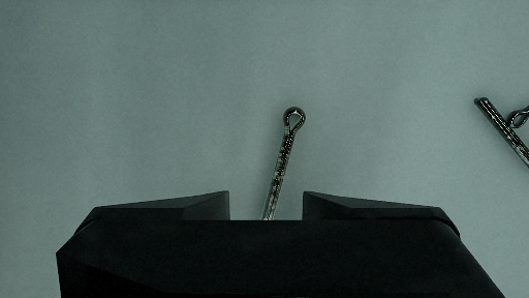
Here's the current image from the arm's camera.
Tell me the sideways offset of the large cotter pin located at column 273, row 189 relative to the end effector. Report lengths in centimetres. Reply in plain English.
The TCP must translate sideways to align with the large cotter pin located at column 273, row 189, by 0.3 centimetres right.
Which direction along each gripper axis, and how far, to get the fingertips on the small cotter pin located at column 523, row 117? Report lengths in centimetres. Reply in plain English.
The hand-frame displacement from the fingertips to the small cotter pin located at column 523, row 117 is 9.7 centimetres right, 2.8 centimetres up and 2.0 centimetres forward.
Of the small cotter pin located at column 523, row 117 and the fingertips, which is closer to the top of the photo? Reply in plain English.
The small cotter pin located at column 523, row 117 is nearer the top of the photo than the fingertips.
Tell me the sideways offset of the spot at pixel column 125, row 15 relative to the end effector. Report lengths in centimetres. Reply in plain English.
The TCP must translate sideways to align with the spot at pixel column 125, row 15, by 4.9 centimetres left.
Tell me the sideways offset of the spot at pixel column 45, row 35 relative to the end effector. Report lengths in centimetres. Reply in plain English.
The TCP must translate sideways to align with the spot at pixel column 45, row 35, by 7.8 centimetres left.
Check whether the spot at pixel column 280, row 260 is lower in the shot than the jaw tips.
Yes.
